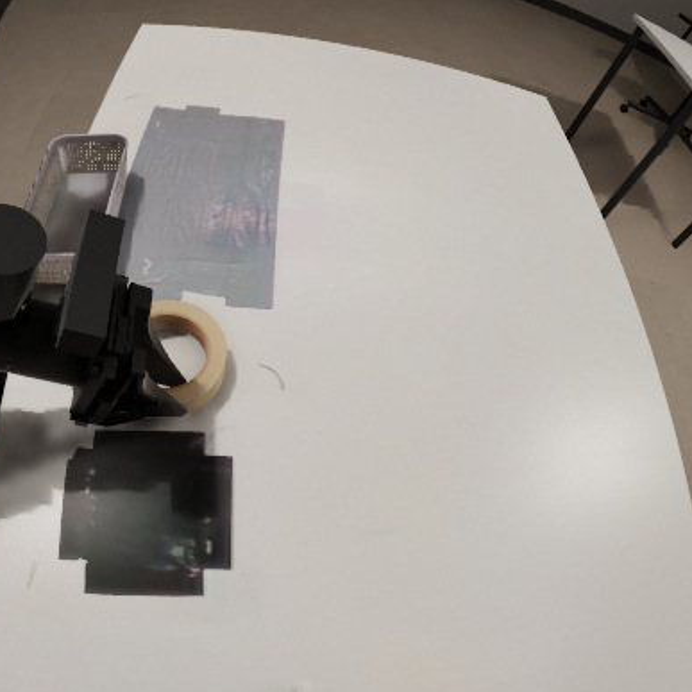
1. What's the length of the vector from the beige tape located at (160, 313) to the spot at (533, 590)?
44.1 centimetres
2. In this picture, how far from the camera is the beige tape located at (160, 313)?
47.9 centimetres
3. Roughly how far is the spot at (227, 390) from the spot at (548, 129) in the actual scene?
75.8 centimetres
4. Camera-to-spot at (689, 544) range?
52.4 centimetres
